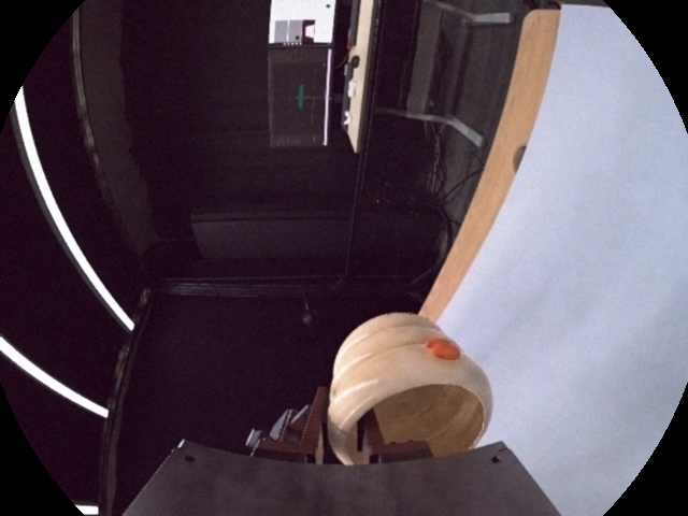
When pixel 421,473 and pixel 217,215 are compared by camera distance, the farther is pixel 217,215.
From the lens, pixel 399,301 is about 177.3 centimetres away.
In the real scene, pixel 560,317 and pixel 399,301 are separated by 158.2 centimetres, point to point.
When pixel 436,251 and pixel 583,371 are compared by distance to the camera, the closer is pixel 583,371.
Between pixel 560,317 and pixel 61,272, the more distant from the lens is pixel 61,272.
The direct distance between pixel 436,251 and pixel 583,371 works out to 169.8 centimetres.
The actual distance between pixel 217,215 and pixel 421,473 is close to 166.4 centimetres.
